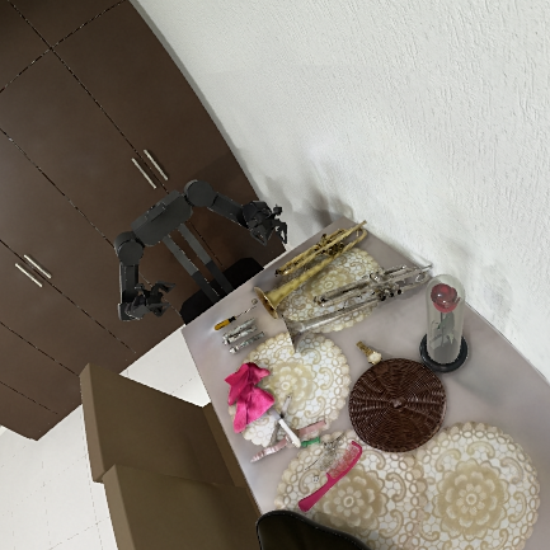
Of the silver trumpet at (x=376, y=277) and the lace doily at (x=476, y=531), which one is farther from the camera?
silver trumpet
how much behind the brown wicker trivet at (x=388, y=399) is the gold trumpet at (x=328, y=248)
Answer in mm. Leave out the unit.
360
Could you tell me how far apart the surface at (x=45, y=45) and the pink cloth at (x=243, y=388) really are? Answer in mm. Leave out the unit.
1833
